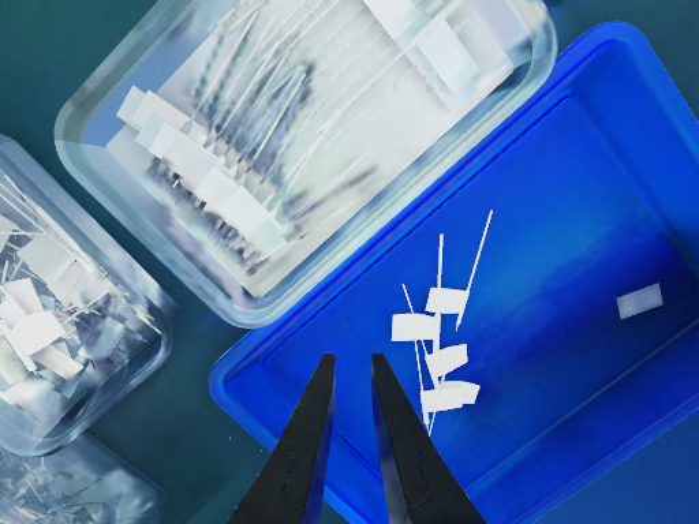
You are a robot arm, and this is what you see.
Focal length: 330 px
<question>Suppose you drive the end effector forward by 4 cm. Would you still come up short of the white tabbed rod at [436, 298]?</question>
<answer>yes</answer>
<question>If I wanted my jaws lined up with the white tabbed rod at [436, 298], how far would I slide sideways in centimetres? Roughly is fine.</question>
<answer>right by 5</answer>
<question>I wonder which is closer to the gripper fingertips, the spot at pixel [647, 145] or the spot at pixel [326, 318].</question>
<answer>spot at pixel [326, 318]</answer>
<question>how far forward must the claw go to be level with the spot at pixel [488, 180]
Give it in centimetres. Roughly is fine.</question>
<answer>12</answer>
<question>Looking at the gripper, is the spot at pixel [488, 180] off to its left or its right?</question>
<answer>right</answer>
